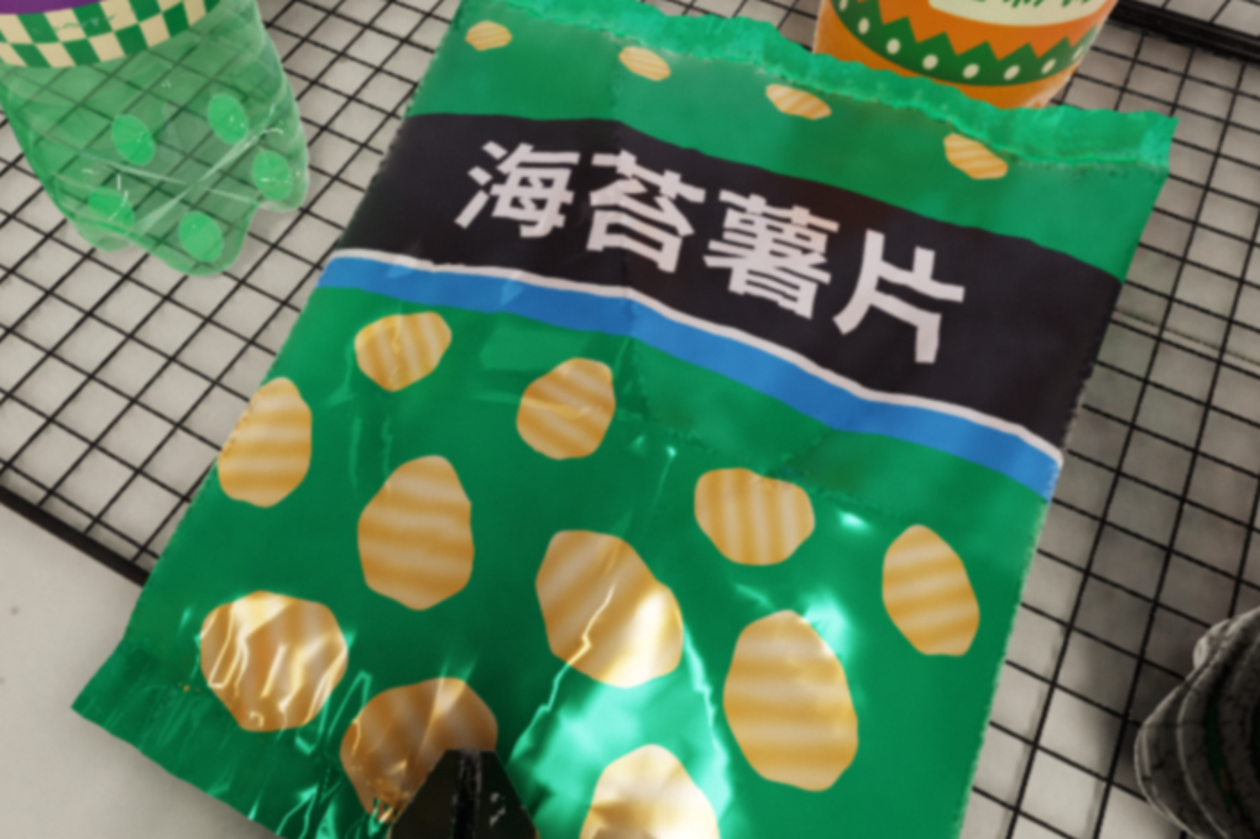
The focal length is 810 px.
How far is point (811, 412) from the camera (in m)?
0.136
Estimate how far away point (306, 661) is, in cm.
13.2
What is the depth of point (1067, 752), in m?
0.144
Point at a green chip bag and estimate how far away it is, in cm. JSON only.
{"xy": [765, 460], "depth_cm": 13.1}
